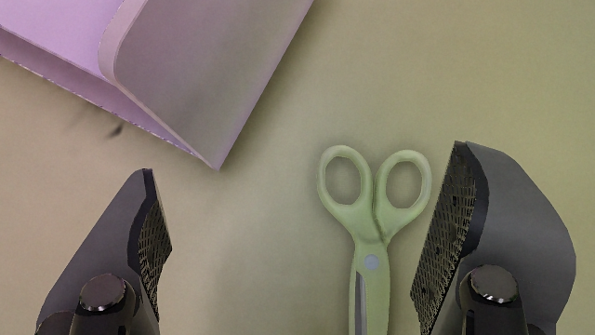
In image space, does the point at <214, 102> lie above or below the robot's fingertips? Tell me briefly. The point at <214, 102> appears above the robot's fingertips in the image.
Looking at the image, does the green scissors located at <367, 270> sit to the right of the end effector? Yes.
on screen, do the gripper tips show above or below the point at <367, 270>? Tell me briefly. The gripper tips appear above the point at <367, 270> in the photo.
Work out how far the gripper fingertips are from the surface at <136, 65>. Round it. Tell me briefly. Looks like 0.05 metres.
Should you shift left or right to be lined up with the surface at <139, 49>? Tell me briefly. Left.
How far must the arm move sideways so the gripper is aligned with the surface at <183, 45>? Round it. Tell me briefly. Around 0.04 metres left.
